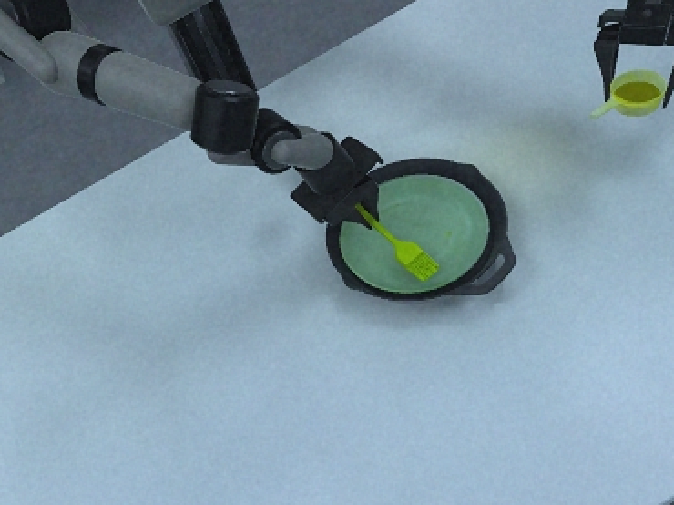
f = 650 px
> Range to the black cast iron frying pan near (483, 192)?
The depth is 830 mm.
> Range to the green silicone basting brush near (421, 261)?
The depth is 782 mm.
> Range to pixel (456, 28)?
The depth is 1061 mm.
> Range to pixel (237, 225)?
The depth is 918 mm.
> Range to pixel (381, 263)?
The depth is 816 mm.
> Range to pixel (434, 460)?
The depth is 674 mm.
